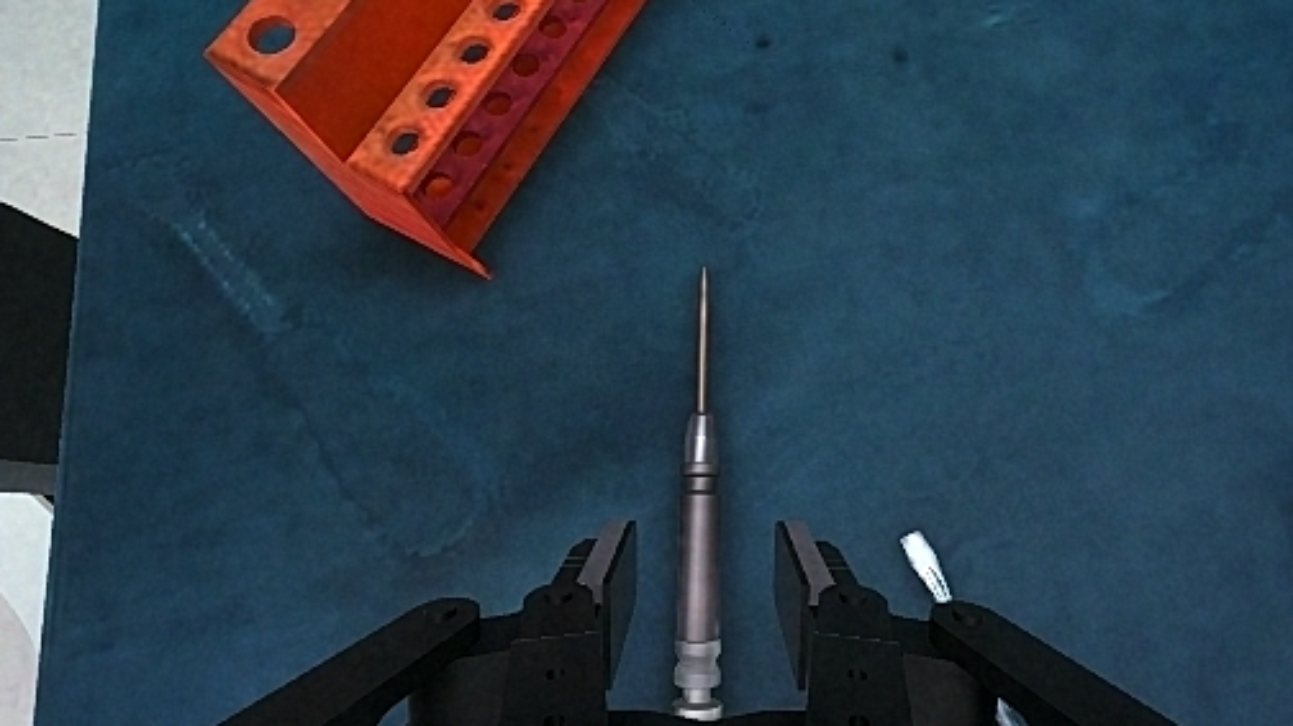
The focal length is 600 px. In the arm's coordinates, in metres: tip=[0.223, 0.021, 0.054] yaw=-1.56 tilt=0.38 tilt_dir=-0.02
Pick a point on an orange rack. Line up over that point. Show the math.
Orange rack: at (481, 134)
Going straight down, the gripper lands at: (703, 557)
Error right in the picture ~ -0.087 m
Error up in the picture ~ 0.153 m
Picture right, in the arm's axes = (cos(yaw), sin(yaw)) = (cos(-1.56), sin(-1.56)) = (0.011, -1.000)
Picture up, in the arm's axes = (-sin(yaw), cos(yaw)) = (1.000, 0.011)
Move = error right * picture right + error up * picture up = -0.087 * (0.011, -1.000) + 0.153 * (1.000, 0.011) = (0.152, 0.089) m
Target = tip + move = (0.223, 0.021) + (0.152, 0.089) = (0.375, 0.110) m
Distance to move = sqrt(0.152**2 + 0.089**2) = 0.176 m
Lined up before moving (within 0.02 m)? 0.176 >= 0.02, so no
